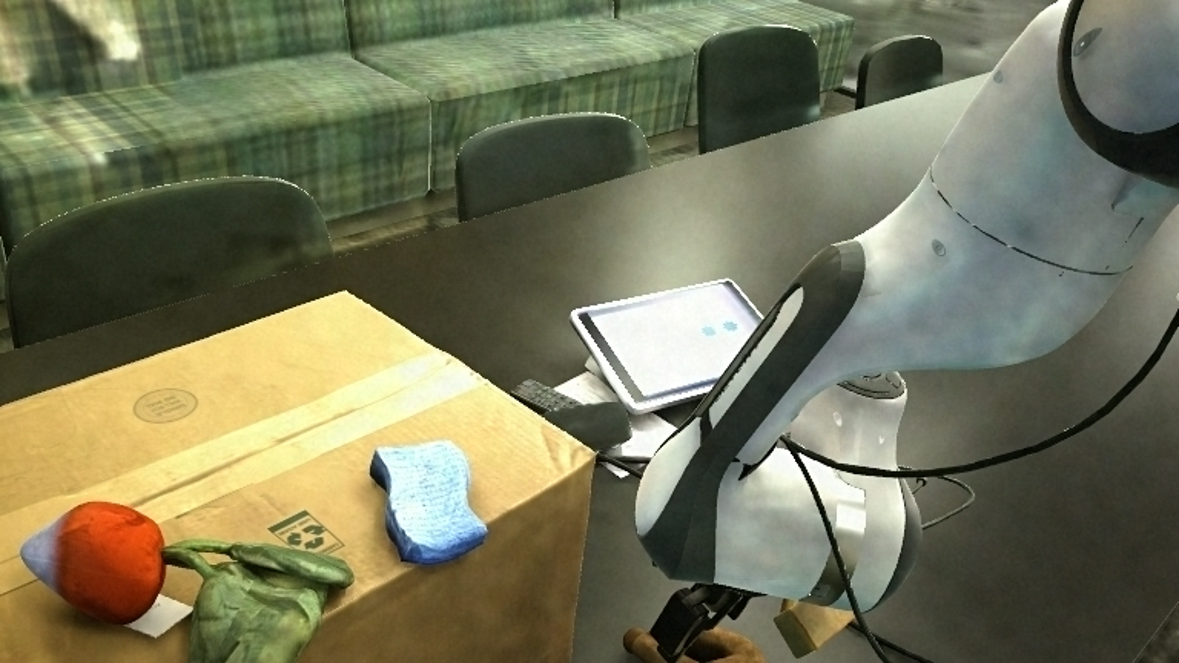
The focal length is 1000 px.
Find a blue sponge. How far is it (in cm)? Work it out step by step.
Position in the image: (413, 478)
Opposite edges: (385, 512), (469, 489)
Span in the image = √((469 − 385)² + (512 − 489)²) = 87 px
Real span ≈ 6.3 cm
Distance = focal length × real span ÷ span in the image = 1000 × 6.3 ÷ 87 = 72.4 cm
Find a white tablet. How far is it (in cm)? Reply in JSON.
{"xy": [645, 364], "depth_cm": 134.6}
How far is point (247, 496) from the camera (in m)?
0.74
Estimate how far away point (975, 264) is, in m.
0.49
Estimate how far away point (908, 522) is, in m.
0.64
